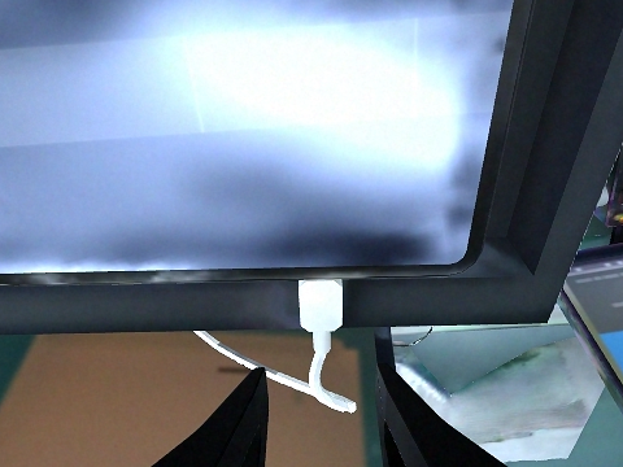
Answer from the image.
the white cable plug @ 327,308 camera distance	11.8 centimetres
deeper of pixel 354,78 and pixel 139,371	pixel 139,371
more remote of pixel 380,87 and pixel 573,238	pixel 573,238
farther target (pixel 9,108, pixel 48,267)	pixel 48,267
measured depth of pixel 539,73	10.6 centimetres
